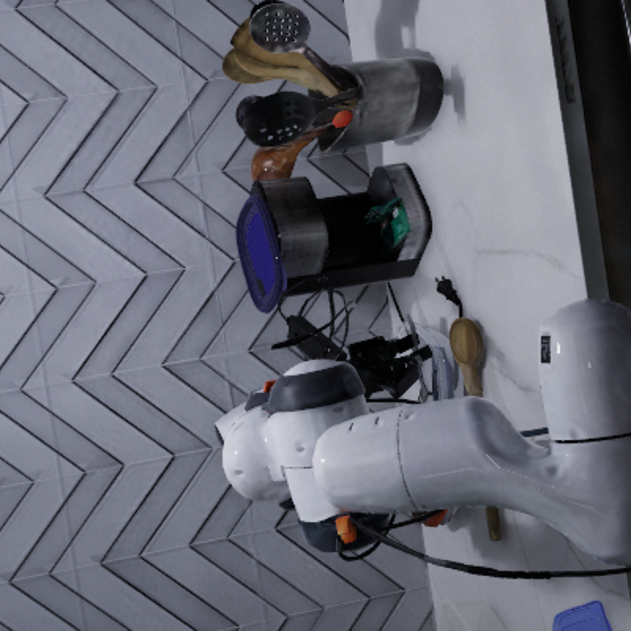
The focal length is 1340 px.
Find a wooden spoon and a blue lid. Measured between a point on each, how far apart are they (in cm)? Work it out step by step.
Wooden spoon: pixel (461, 327), depth ≈ 198.8 cm
Blue lid: pixel (254, 262), depth ≈ 211.9 cm
Difference across the image ≈ 31.4 cm
Depth difference = 211.9 - 198.8 = 13.1 cm
Distance = √(difference across the image² + depth difference²) = √(31.4² + 13.1²) = 34.0 cm
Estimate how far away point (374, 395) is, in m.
2.270
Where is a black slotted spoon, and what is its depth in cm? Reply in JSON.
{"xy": [286, 114], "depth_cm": 178.1}
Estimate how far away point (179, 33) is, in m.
2.191
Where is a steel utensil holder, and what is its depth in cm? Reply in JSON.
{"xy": [399, 109], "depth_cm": 193.2}
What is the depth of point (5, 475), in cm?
212.8
